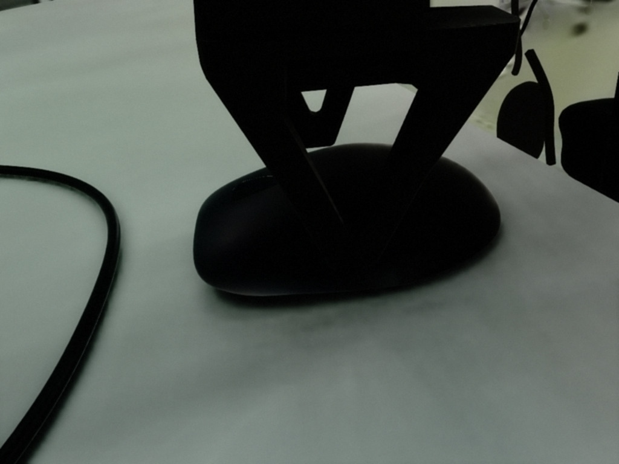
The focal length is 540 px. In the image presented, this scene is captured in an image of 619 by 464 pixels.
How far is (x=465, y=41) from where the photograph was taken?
10.9 cm

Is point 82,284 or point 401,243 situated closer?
point 401,243

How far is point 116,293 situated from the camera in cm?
20.1

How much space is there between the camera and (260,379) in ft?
0.509

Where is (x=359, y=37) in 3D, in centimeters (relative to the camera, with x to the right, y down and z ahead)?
(1.0, -3.9, 10.7)

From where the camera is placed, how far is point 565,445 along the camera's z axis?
4.93 inches

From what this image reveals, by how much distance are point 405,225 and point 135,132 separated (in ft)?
0.759

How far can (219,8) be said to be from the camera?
0.102 meters

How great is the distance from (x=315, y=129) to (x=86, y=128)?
0.205m

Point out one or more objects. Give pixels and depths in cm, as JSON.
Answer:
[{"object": "black cable", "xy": [75, 345], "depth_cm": 17.1}]

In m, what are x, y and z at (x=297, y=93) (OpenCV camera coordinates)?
(-0.005, -0.059, 0.228)

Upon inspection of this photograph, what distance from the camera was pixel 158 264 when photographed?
213mm

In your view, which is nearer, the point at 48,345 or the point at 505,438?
the point at 505,438

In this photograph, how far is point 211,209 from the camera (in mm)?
197

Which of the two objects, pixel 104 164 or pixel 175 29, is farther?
pixel 175 29

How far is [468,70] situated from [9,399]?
0.159 meters

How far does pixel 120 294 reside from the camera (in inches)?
7.87
